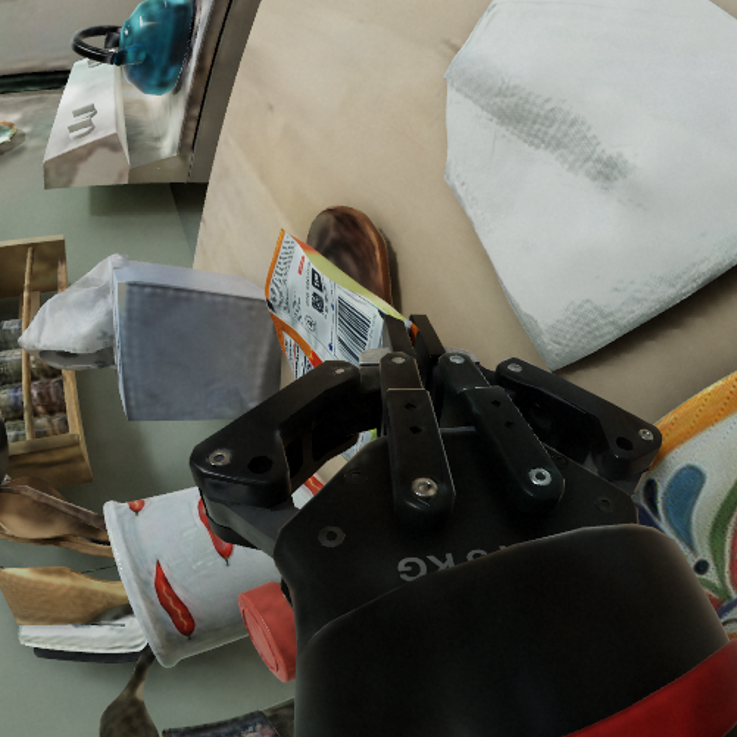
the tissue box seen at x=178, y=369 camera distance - 29.2 centimeters
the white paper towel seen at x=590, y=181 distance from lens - 11.7 centimeters
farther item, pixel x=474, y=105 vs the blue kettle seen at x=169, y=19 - The blue kettle seen at x=169, y=19
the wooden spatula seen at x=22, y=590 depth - 21.4 centimeters
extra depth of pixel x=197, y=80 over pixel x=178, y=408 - 17.3 centimeters
